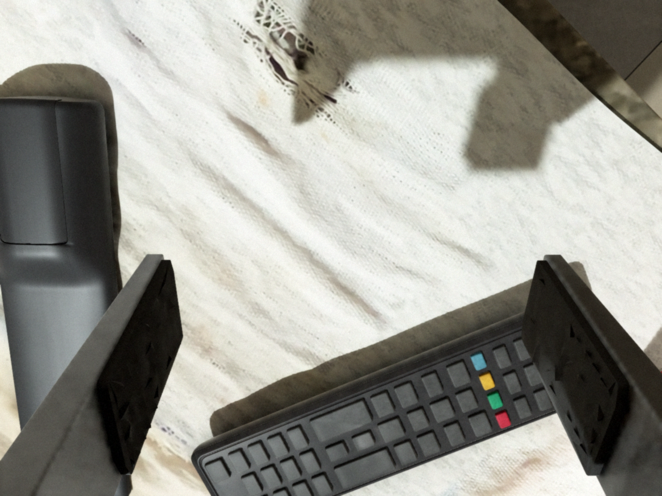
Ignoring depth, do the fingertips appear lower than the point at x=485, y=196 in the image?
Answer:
Yes.
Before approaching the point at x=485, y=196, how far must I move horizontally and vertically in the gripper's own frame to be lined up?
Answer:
Right by 56 mm, down by 10 mm.
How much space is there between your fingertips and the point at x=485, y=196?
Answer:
105 mm.
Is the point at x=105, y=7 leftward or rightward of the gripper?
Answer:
Left.
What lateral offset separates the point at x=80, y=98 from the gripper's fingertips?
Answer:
Left by 101 mm.
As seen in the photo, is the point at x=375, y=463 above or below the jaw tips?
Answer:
Below.
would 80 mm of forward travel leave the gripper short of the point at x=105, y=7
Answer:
Yes.
